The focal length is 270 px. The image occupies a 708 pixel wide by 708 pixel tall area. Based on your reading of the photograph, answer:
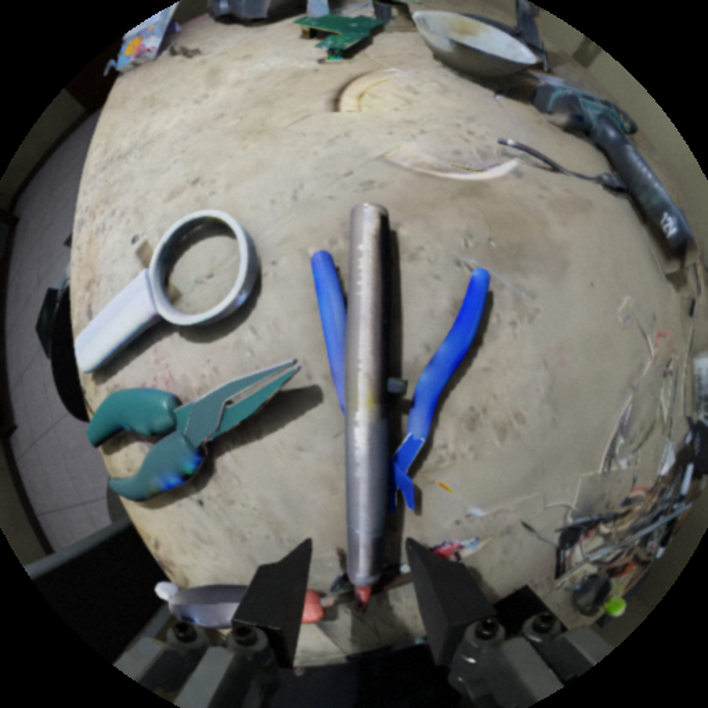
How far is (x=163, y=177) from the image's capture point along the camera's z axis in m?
0.129

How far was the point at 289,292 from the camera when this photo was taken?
12.4cm

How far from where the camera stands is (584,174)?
0.130 meters

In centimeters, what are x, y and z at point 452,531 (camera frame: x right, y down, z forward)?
(5.4, 9.6, 11.8)

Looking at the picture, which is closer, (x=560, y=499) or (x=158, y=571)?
(x=560, y=499)

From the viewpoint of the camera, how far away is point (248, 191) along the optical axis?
127mm

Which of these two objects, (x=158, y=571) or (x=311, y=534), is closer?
(x=311, y=534)

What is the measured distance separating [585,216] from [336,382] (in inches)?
8.23

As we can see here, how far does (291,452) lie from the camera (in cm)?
12.1

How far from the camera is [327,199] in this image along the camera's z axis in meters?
0.127

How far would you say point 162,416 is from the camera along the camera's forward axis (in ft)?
0.344

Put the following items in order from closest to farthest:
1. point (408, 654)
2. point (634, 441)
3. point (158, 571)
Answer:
point (408, 654) → point (634, 441) → point (158, 571)

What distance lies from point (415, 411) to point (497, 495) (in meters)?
0.074

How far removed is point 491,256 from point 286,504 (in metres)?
0.166

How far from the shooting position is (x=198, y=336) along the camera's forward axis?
0.404 feet

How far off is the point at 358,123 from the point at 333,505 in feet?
0.730

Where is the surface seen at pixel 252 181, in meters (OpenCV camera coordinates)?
(-0.059, -0.100, 0.128)

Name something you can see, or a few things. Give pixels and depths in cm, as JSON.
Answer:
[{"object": "white magnifier", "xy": [194, 252], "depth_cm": 11.6}, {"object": "green handled needle nose pliers", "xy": [137, 416], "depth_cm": 10.4}, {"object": "cordless drill", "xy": [542, 111], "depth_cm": 12.8}, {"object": "blue handled pliers", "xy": [470, 324], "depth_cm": 11.0}, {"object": "long grey rod", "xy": [365, 462], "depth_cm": 9.3}, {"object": "green circuit board", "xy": [332, 54], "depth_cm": 12.9}]
